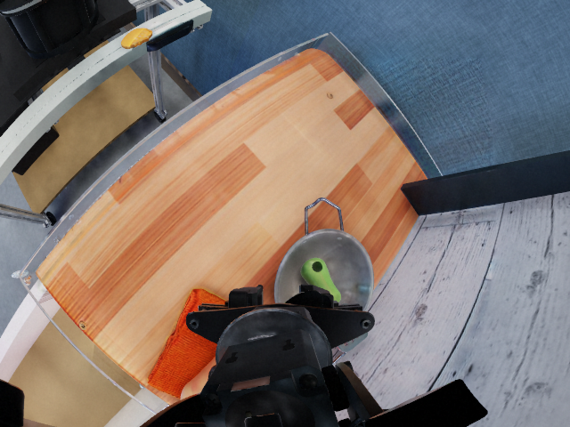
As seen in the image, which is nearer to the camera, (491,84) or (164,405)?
(164,405)

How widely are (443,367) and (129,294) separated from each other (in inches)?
9.33

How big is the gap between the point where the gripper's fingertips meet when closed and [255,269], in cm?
3.8

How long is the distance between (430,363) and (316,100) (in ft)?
0.872

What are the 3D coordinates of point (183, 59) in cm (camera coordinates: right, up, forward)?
(-28.2, 42.7, 56.5)

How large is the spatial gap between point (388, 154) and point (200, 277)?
24.8 cm

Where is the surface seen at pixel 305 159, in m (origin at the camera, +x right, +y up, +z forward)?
(0.020, 0.052, 0.238)

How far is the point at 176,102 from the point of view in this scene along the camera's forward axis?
0.675 m

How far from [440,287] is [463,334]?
56 millimetres

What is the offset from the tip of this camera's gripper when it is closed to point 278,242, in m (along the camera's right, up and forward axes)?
(-0.003, 0.042, 0.033)

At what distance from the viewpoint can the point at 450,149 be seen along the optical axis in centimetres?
30.0

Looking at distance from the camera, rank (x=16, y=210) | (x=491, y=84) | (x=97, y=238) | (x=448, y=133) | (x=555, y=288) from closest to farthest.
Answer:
(x=555, y=288), (x=97, y=238), (x=491, y=84), (x=448, y=133), (x=16, y=210)

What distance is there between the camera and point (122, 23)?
0.562 feet

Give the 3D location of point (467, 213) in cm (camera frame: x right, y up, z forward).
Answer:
(19.4, 0.0, 21.9)

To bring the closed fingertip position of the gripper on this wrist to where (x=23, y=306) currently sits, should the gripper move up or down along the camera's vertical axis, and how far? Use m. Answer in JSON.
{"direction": "down", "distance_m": 0.019}

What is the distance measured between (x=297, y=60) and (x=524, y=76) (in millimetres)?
269

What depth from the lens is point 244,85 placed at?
223 mm

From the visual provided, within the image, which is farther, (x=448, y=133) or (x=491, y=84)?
(x=448, y=133)

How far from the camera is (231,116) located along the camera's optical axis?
0.215 meters

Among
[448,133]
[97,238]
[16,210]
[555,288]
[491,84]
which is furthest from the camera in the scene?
[16,210]

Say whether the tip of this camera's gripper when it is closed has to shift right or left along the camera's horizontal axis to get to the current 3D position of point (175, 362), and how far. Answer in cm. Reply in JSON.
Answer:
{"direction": "left", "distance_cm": 8.7}

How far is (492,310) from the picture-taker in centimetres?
12.4

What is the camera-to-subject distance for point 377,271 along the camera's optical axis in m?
0.255

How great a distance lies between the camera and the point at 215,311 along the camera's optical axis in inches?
4.77

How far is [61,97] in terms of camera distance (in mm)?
152

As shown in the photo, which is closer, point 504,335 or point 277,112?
point 504,335

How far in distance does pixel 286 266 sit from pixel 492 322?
0.552 ft
